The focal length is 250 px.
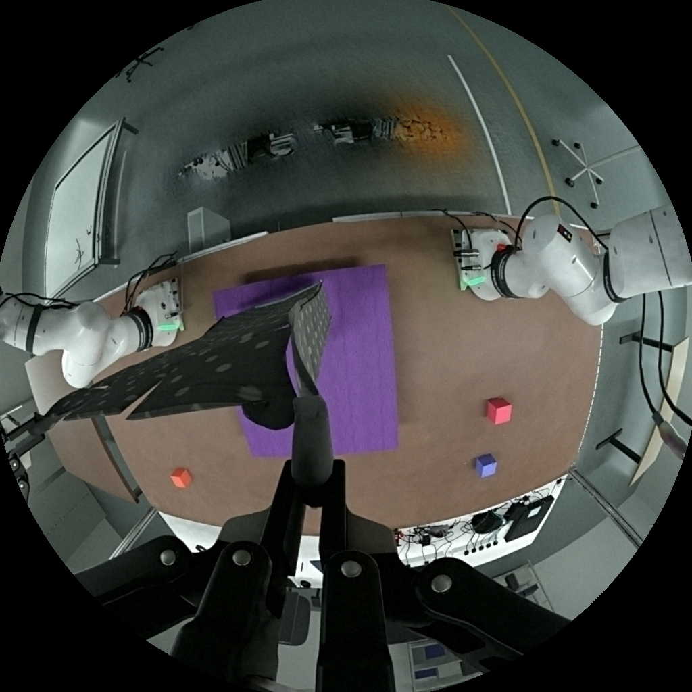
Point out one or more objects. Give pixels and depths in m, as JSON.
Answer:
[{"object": "pinkish-red block", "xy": [495, 415], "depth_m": 0.664}]

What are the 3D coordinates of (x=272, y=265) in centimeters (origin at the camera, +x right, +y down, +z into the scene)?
(-20.5, -22.6, 64.0)

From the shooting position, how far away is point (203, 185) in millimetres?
1230

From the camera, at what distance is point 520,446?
29.77 inches

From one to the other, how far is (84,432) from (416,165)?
2705 mm

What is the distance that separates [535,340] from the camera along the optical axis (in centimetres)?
66.5

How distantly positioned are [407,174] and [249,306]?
1301 millimetres

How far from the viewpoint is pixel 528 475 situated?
793 millimetres

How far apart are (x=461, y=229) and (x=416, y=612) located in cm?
75.0

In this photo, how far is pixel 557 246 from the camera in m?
0.246

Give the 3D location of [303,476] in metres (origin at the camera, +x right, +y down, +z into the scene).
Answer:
(-0.012, 0.038, 0.064)

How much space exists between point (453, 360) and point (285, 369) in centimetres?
68.0

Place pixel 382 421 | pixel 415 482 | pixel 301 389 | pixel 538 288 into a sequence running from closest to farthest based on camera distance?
1. pixel 301 389
2. pixel 538 288
3. pixel 382 421
4. pixel 415 482

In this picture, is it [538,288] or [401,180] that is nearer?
[538,288]

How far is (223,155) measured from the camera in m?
1.181

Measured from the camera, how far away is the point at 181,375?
0.122m

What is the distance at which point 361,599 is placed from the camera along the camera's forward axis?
1.12 inches

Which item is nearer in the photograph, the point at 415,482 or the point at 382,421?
the point at 382,421
